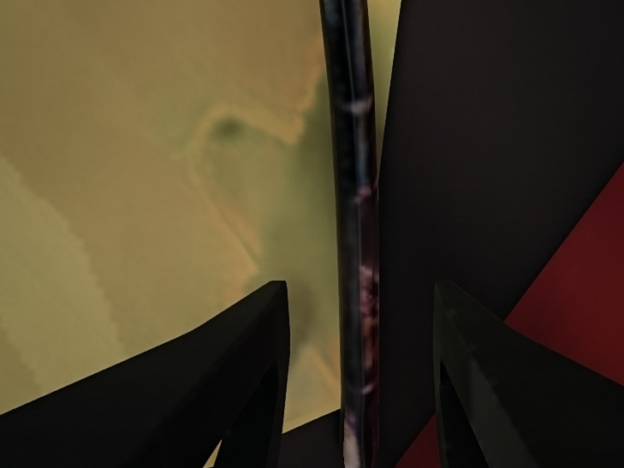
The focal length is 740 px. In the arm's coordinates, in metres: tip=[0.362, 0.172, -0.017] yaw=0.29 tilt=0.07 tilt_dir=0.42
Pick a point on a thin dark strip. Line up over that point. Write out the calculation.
Thin dark strip: pixel (354, 200)
Where the gripper would land: (357, 261)
Gap right in the picture ≈ 0.000 m
Gap up in the picture ≈ 0.014 m
Picture right, in the arm's axes = (cos(yaw), sin(yaw)) = (cos(0.29), sin(0.29)) = (0.958, 0.286)
Picture up, in the arm's axes = (-sin(yaw), cos(yaw)) = (-0.286, 0.958)
Move = gap right × picture right + gap up × picture up = 0.000 × (0.958, 0.286) + 0.014 × (-0.286, 0.958) = (-0.004, 0.013) m
Goal = tip + move = (0.362, 0.172) + (-0.004, 0.013) = (0.358, 0.185) m
Distance to move = √((-0.004)² + 0.013²) = 0.014 m
Already lined up (within 0.02 m)? 0.014 < 0.02, so yes
